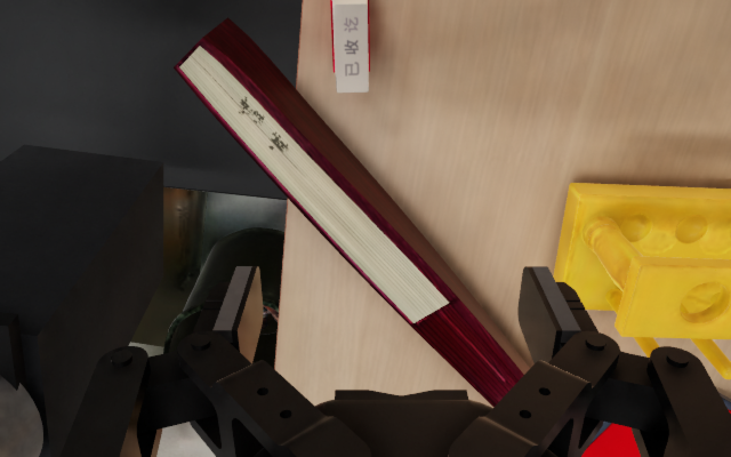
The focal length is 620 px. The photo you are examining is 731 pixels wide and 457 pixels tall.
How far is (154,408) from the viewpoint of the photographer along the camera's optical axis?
154 mm

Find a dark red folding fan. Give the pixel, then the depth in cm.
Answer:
[280,121], 29.1 cm

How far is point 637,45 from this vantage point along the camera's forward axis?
0.31 metres

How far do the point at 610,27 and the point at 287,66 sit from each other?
0.58 metres

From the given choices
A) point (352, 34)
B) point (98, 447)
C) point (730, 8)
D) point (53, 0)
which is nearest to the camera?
point (98, 447)

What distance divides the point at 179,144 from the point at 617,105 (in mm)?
673

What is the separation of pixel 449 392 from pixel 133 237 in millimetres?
479

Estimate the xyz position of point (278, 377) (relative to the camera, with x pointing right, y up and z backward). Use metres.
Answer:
(-0.020, -0.034, -0.139)

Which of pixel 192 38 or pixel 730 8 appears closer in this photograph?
pixel 730 8

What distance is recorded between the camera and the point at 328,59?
0.31 m

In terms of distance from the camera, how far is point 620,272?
29.0cm

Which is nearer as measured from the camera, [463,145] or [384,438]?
[384,438]

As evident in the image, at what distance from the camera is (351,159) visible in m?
0.32

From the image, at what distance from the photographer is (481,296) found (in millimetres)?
373

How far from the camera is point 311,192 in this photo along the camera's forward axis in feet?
1.02

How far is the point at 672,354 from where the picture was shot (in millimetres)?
151

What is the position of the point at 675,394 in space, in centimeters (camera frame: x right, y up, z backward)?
(7.1, -3.8, -14.1)

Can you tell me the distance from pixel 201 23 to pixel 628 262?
2.184 ft
